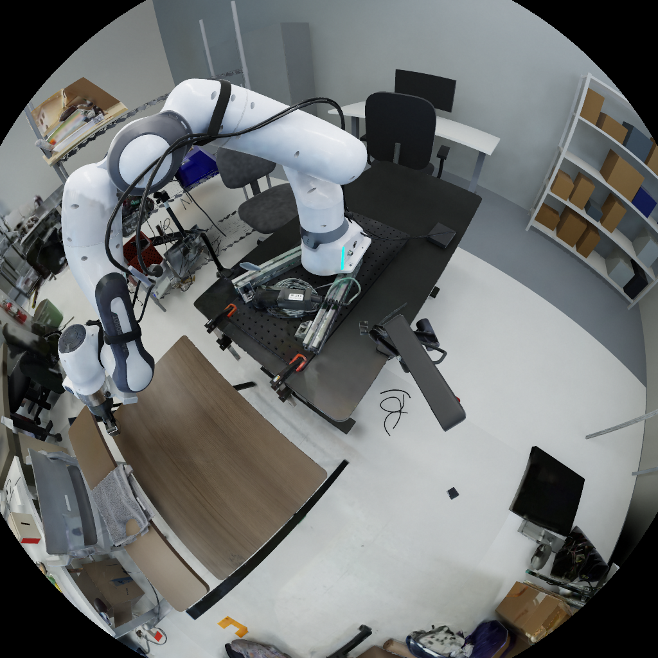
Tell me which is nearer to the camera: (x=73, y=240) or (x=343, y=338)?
(x=73, y=240)

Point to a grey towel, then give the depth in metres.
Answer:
[123,493], 0.391 metres

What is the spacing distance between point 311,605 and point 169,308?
7.117 ft

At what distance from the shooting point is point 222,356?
1.513 meters

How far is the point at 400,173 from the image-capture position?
111.2cm

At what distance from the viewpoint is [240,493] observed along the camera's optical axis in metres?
0.536

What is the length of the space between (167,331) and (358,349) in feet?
5.231

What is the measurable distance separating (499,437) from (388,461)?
667 millimetres

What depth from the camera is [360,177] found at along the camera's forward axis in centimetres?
109.3

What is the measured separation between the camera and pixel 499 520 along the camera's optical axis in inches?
36.06

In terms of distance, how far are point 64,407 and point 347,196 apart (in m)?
2.702

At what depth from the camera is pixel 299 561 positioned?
92.2 cm

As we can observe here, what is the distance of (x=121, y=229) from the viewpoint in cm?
29.8

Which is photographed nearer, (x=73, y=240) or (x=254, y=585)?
(x=73, y=240)

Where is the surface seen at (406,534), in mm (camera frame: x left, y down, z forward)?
(-384, 1019, 965)

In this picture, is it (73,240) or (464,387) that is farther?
(464,387)

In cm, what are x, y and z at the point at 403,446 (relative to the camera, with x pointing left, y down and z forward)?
(-38.4, 60.5, 119.9)

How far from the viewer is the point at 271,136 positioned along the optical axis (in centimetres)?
32.4
